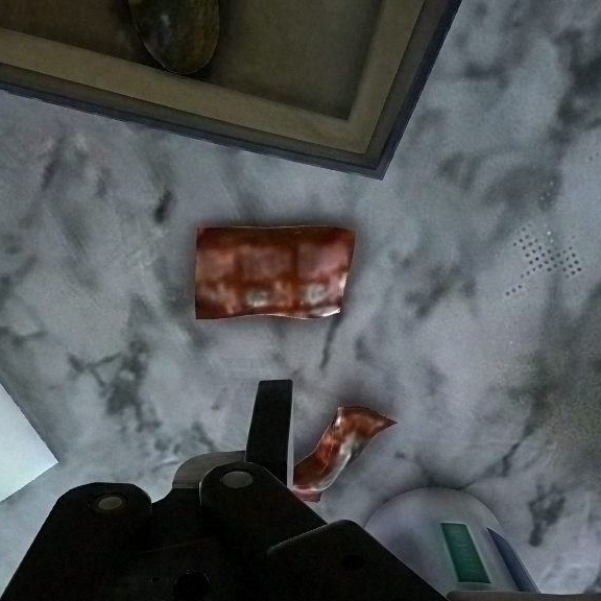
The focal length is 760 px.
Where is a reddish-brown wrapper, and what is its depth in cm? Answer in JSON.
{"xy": [307, 287], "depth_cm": 29.9}
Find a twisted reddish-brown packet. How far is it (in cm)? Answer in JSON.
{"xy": [330, 450], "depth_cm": 31.1}
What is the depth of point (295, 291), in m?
0.300
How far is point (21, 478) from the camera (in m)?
0.337
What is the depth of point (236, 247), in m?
0.298
